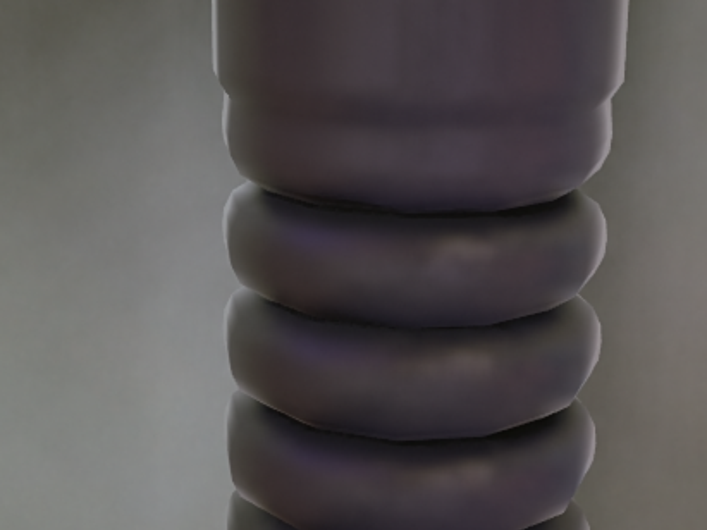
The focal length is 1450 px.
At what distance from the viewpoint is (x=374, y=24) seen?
0.071 metres

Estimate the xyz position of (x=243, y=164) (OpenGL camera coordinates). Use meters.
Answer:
(-0.006, 0.005, -0.079)

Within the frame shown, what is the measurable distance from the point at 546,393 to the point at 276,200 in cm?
1.8

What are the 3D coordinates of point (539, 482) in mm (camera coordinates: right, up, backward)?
(10, -12, -80)

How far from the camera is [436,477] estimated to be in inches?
3.06

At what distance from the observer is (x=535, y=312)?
0.261ft

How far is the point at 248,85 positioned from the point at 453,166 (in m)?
0.012

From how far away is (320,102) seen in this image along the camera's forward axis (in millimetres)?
73

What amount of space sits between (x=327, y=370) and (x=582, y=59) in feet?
0.069

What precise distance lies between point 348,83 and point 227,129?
1.1cm

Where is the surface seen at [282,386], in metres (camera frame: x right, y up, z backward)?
(-0.004, -0.007, -0.078)

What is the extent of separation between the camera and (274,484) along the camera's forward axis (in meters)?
0.081

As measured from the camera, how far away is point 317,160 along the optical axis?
0.074 metres

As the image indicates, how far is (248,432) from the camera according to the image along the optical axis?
8.3cm

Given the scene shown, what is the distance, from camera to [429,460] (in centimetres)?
7.8

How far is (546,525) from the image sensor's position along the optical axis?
0.084 meters
